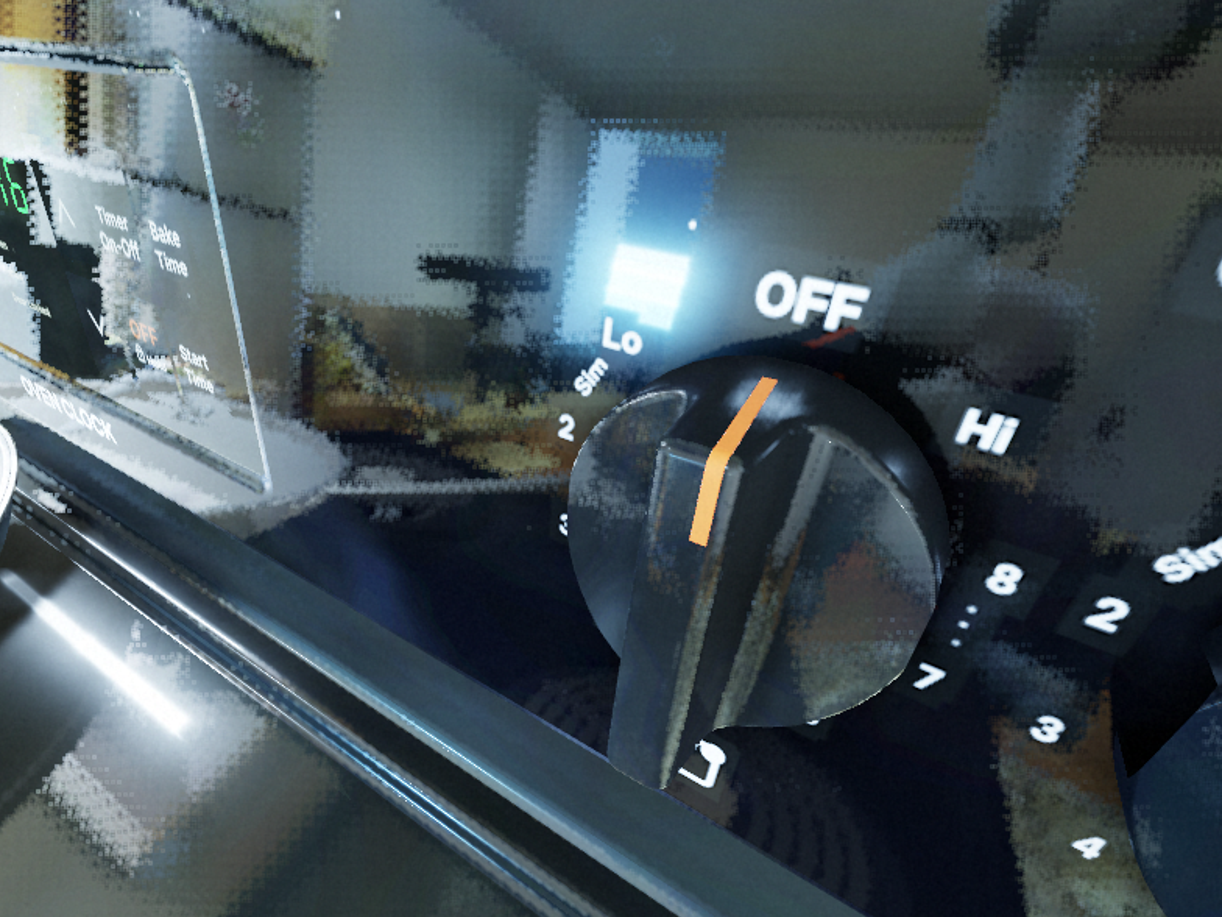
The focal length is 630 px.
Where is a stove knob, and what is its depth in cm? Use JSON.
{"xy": [759, 470], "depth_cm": 5.9}
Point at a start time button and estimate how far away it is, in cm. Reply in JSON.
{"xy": [195, 353], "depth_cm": 15.8}
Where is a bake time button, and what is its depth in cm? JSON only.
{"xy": [178, 254], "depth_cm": 14.5}
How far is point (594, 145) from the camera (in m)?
0.080
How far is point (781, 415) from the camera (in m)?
0.064
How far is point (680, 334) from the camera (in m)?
0.084
